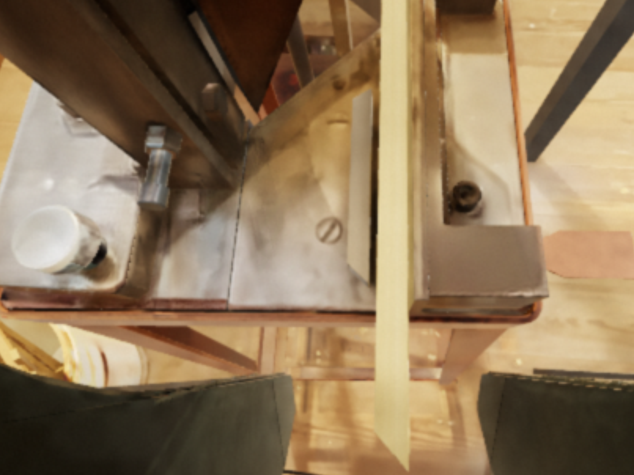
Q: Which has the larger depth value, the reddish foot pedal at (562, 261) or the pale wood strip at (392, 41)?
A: the reddish foot pedal
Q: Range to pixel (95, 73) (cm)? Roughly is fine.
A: 13 cm
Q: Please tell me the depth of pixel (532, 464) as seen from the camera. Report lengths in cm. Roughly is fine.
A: 7 cm
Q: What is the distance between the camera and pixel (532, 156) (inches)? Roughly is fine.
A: 44 in
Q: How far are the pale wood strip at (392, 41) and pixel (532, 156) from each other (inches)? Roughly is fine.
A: 44 in
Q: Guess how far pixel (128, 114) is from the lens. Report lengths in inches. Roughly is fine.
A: 6 in
